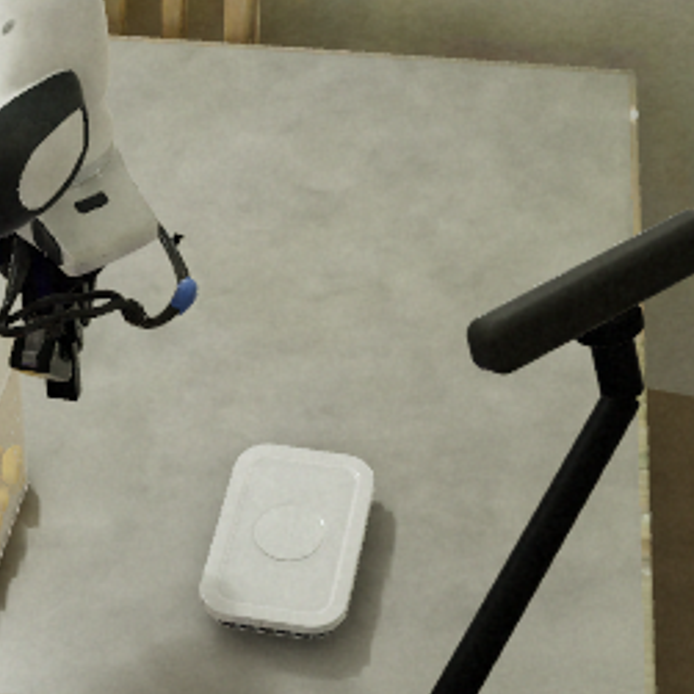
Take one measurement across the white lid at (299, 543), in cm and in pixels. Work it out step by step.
Actual span ≈ 10.6 cm
Opposite edges: (217, 525), (358, 556)
Span in the image = sqrt((358 - 217)^2 + (556 - 525)^2) = 144 px
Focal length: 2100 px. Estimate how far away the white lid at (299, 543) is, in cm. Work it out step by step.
Depth = focal length * actual span / span in the image = 2100 * 10.6 / 144 = 154.6 cm
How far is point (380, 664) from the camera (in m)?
1.483
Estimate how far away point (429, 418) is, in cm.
165.9
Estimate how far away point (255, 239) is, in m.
1.807
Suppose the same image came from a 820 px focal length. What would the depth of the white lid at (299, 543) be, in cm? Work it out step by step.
Depth = focal length * actual span / span in the image = 820 * 10.6 / 144 = 60.4 cm
